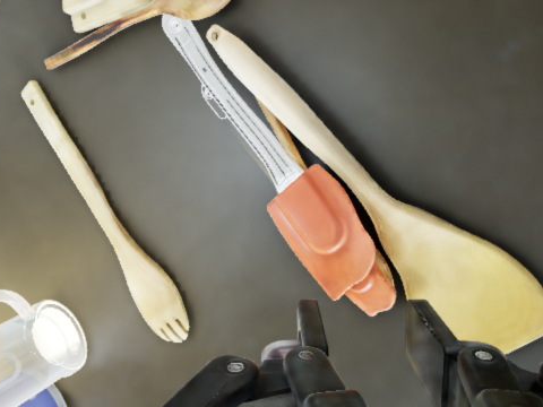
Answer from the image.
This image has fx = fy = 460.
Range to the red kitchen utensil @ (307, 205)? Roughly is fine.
I'd estimate 32 centimeters.
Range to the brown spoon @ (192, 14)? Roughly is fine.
I'd estimate 34 centimeters.
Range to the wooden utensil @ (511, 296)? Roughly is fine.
I'd estimate 29 centimeters.
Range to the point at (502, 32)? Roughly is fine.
I'd estimate 27 centimeters.
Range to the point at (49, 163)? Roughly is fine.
I'd estimate 48 centimeters.
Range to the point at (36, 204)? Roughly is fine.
I'd estimate 51 centimeters.
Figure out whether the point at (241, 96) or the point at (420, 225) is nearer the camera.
The nearer one is the point at (420, 225).
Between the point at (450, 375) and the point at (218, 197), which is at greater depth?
That would be the point at (218, 197).
